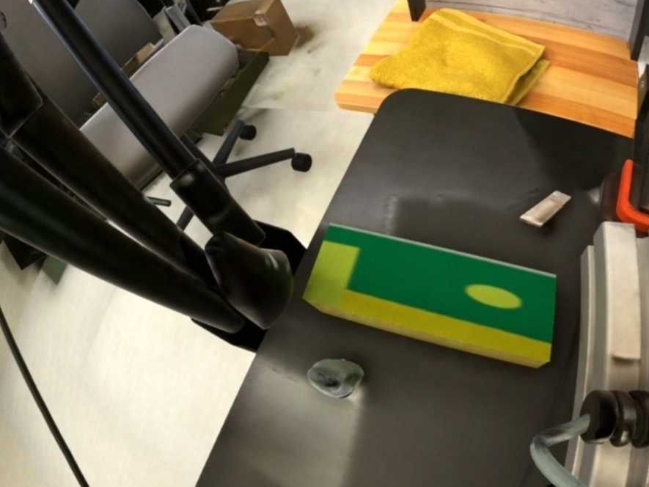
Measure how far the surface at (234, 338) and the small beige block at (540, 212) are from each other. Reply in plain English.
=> The direct distance between the surface at (234, 338) and the small beige block at (540, 212) works out to 17.7 centimetres.
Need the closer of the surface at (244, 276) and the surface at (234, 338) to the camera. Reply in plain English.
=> In the comparison between the surface at (244, 276) and the surface at (234, 338), the closer to the camera is the surface at (244, 276).
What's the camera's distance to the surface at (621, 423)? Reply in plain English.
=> In camera coordinates, the surface at (621, 423) has a depth of 7.4 centimetres.
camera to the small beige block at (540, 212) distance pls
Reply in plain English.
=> The estimated depth of the small beige block at (540, 212) from the camera is 17.8 centimetres.
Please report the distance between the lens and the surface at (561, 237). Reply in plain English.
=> From the lens, the surface at (561, 237) is about 17.2 centimetres away.
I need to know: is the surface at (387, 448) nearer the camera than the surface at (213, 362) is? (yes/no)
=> Yes
